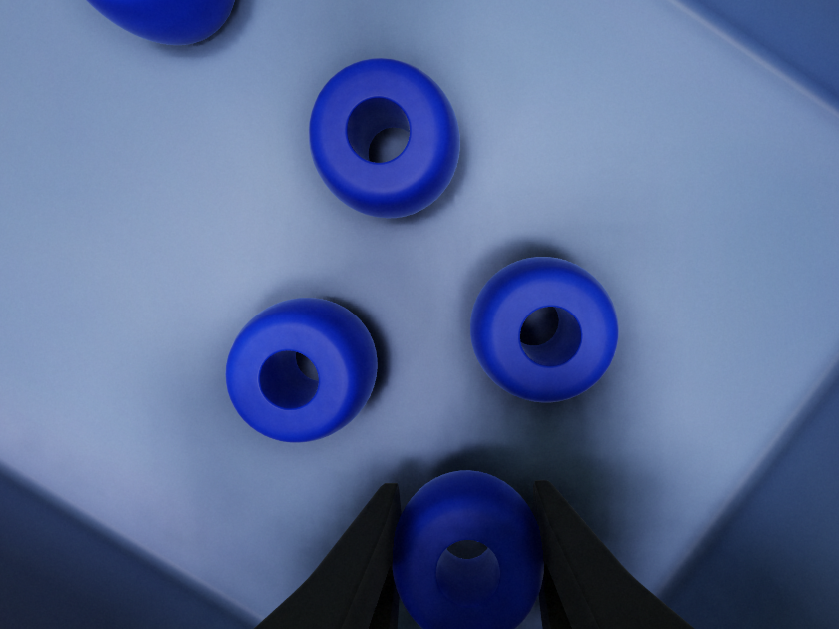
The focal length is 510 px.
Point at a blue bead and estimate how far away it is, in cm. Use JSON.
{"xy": [431, 597], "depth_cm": 8.6}
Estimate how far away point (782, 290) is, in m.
0.111
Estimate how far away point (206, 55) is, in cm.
10.8
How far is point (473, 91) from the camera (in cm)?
10.8
